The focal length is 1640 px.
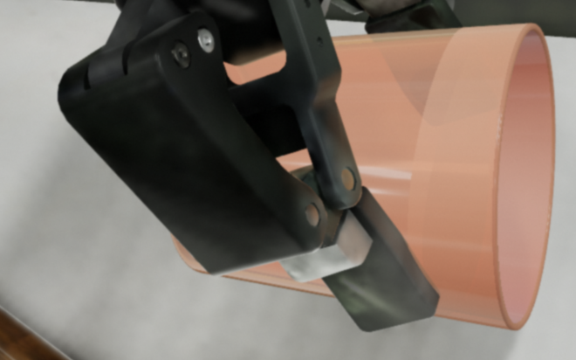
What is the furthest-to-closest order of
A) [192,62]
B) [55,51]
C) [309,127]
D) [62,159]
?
[55,51], [62,159], [309,127], [192,62]

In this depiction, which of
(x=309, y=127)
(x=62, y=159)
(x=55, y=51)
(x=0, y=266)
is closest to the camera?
(x=309, y=127)

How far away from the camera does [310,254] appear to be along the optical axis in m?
0.360

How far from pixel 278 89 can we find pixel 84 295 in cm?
12.8

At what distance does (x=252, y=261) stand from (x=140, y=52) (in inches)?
2.18

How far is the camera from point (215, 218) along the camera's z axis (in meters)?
0.337

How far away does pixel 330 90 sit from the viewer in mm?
355

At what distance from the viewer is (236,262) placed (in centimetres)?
34.6

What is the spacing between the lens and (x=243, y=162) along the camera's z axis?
0.326m

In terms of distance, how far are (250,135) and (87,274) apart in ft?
0.477

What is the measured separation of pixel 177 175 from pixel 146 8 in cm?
3.4

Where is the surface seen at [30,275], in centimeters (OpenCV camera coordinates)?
(-7.3, 2.7, 46.4)

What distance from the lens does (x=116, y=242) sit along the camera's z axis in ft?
1.543

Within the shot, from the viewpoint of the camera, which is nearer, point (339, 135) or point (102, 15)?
point (339, 135)

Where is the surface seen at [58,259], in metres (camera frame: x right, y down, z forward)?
(-0.065, 0.023, 0.467)

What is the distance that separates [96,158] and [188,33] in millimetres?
182

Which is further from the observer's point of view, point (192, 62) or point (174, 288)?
point (174, 288)

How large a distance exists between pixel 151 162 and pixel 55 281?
0.142 meters

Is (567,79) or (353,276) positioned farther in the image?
(567,79)

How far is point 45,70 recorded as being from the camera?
53.0cm

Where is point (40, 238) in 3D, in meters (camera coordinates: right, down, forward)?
(-0.071, 0.017, 0.474)

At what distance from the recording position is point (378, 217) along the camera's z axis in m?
0.368

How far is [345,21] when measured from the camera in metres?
0.536
